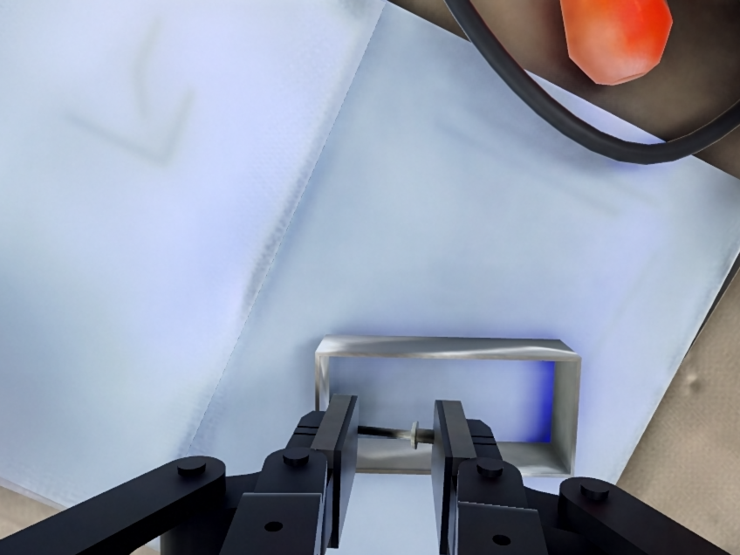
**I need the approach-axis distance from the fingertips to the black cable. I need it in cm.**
4 centimeters

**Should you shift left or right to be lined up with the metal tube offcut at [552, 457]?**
Right

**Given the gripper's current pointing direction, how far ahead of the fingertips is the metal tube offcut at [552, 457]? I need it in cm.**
5 centimeters

